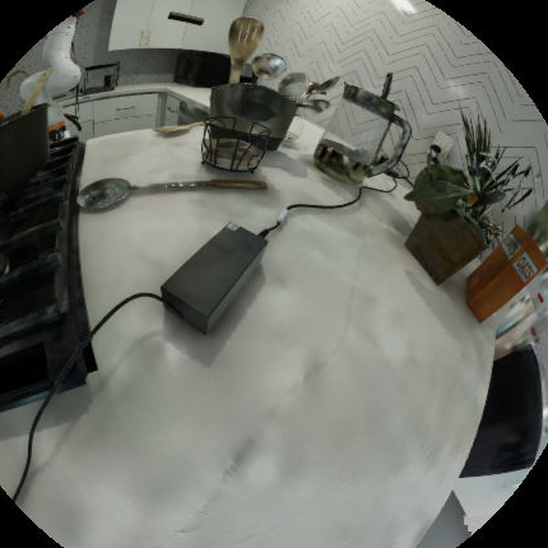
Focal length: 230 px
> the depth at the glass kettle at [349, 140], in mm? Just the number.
443
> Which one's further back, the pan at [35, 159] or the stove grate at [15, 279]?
pan
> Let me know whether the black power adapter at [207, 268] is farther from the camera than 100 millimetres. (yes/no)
Yes
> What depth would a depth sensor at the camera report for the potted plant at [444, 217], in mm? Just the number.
317
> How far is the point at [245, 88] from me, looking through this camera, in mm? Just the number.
369
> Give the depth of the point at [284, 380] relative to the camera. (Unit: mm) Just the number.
175
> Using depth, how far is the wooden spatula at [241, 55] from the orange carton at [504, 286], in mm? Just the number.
683
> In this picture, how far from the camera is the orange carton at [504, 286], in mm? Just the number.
293
